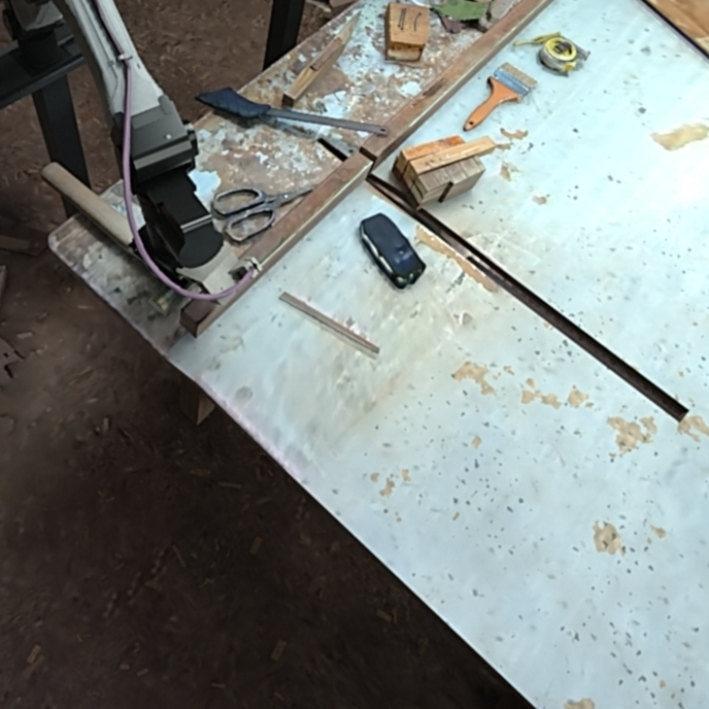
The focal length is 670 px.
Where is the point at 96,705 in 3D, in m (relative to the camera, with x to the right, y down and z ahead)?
(-0.527, 0.698, 1.385)

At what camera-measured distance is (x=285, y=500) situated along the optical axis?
1.616 m

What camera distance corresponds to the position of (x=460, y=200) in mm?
1081

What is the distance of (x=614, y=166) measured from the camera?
3.859 feet

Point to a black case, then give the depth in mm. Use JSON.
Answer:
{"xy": [401, 254], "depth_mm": 995}

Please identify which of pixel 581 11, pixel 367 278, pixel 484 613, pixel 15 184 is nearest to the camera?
pixel 484 613

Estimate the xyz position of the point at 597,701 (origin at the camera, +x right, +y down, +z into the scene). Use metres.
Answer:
(0.259, 0.377, 0.871)

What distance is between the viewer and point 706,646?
36.40 inches

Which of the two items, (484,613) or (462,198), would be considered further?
(462,198)

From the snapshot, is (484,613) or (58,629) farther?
(58,629)

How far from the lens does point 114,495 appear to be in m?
1.515

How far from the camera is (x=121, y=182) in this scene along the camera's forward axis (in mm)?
952

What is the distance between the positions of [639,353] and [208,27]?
1764 mm

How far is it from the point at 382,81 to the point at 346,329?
482 millimetres

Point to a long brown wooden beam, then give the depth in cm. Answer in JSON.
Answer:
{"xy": [272, 245], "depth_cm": 92.2}

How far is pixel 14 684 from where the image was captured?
135.5 centimetres

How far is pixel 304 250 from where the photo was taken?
3.230ft

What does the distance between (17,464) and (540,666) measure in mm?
1149

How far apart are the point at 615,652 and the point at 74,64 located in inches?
43.85
